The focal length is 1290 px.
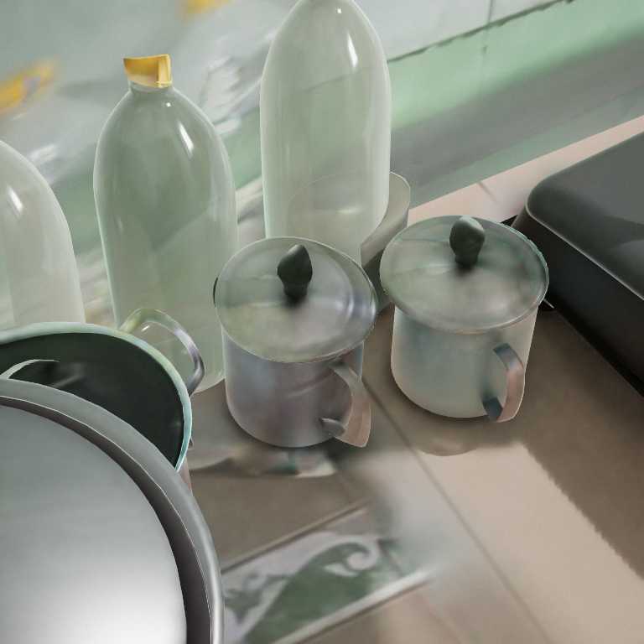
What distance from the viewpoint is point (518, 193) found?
44.73 inches

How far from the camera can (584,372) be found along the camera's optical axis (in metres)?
1.002

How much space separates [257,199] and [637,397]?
0.332 meters

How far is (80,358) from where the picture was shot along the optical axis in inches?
32.08

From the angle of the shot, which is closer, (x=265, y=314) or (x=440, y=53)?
(x=265, y=314)

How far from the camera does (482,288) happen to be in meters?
0.897

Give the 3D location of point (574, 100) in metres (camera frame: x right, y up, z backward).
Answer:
(0.223, 0.196, -1.137)

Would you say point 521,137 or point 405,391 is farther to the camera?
point 521,137

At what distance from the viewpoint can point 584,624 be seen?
85.9cm

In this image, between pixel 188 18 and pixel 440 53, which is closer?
pixel 188 18

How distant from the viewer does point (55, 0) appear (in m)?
0.791

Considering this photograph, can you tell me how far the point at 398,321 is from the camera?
94.1cm

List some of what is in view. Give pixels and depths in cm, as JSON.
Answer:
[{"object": "large steel pot", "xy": [145, 313], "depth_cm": 83.9}, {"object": "tall steel steamer", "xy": [158, 500], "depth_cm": 44.9}]

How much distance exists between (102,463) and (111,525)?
2.9cm

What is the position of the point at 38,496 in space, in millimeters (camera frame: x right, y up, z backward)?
(-96, -59, -436)

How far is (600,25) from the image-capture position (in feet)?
3.561

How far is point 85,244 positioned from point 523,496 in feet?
1.208

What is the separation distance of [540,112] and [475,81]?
0.328 feet
